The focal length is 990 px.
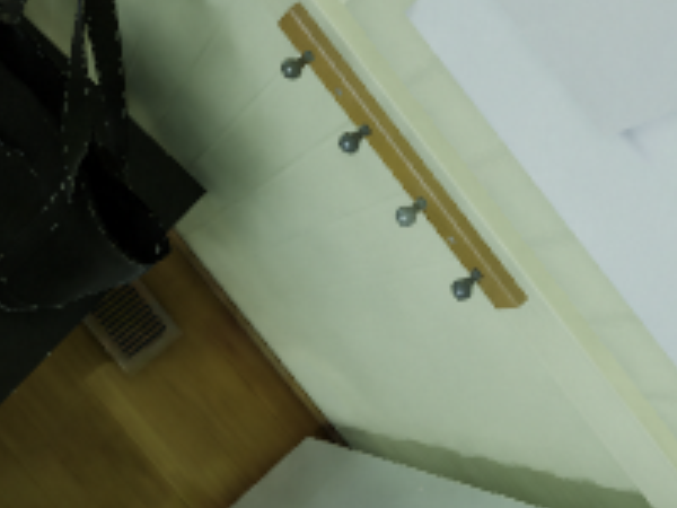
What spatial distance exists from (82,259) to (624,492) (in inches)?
26.93

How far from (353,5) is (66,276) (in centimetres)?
64.8

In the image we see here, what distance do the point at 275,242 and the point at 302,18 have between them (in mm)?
645

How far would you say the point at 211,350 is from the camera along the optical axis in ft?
6.374

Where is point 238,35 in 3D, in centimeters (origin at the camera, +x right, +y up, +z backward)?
(-10.4, 22.8, -102.4)

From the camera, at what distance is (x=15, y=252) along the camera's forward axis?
4.292ft

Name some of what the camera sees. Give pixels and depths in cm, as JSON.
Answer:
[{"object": "black bag", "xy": [22, 187], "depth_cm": 124.0}]

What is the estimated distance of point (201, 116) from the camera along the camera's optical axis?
1313 millimetres

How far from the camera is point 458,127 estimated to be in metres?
0.791

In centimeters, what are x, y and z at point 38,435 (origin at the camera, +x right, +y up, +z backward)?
(-53.8, -32.2, -183.6)

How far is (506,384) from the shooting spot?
3.586 ft

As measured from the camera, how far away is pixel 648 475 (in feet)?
2.983

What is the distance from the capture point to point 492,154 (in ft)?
2.552

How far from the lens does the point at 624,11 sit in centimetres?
52.6
